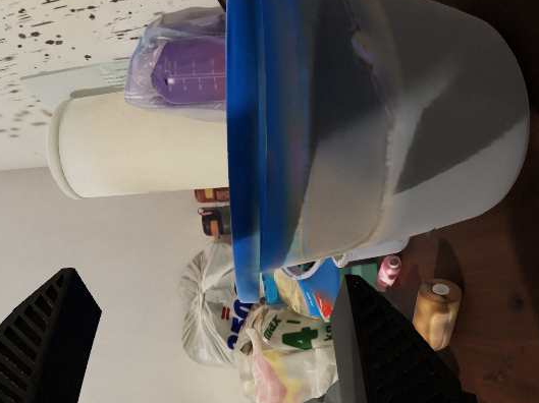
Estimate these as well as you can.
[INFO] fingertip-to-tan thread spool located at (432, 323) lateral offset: 139 millimetres to the right
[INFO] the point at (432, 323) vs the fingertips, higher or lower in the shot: lower
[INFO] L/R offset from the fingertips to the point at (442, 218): 109 millimetres to the right
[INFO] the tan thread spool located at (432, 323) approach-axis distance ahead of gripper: 32 millimetres
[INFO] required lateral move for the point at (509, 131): right
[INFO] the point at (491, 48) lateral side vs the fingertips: right
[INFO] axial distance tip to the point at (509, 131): 56 millimetres
